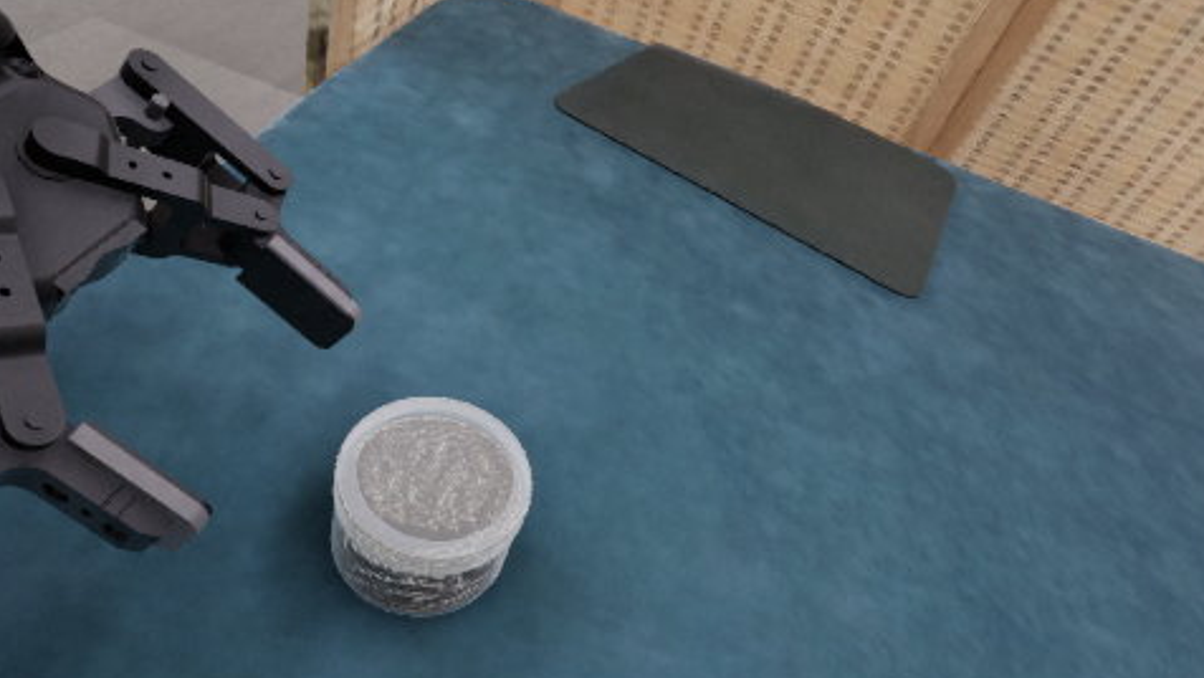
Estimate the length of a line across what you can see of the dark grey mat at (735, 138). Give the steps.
Actual size ≈ 25.9 cm
Opposite edges: (600, 70), (939, 240)
Size in pixels = √((939 - 600)² + (240 - 70)²) = 379 px
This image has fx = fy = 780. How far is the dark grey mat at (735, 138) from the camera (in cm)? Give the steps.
Distance from the camera = focal length · actual size / size in pixels = 780 · 25.9 / 379 = 53.3 cm
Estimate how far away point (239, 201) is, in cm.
24.2
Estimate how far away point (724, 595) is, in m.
0.279
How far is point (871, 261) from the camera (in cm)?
47.1
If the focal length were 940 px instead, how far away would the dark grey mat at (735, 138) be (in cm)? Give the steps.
Distance from the camera = focal length · actual size / size in pixels = 940 · 25.9 / 379 = 64.2 cm
